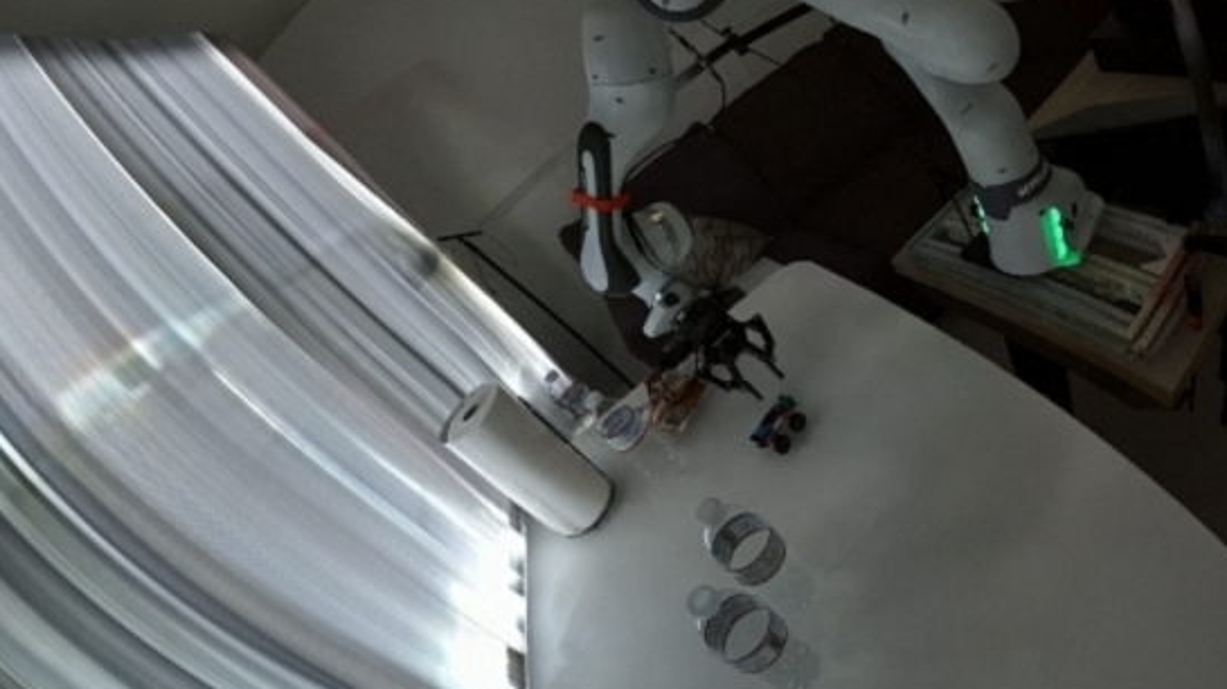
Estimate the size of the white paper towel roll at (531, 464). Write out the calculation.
Physical span ≈ 30.4 cm
Endpoints: (459, 404), (596, 518)
Apparent span = sqrt((596 - 459)^2 + (518 - 404)^2) = 178 px
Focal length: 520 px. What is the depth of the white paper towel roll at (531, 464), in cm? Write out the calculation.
Distance = focal length * physical span / apparent span = 520 * 30.4 / 178 = 88.8 cm
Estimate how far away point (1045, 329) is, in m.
0.527
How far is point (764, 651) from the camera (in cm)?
38.7
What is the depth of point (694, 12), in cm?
42.4
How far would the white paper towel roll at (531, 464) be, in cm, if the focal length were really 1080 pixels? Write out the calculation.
Distance = focal length * physical span / apparent span = 1080 * 30.4 / 178 = 184.4 cm
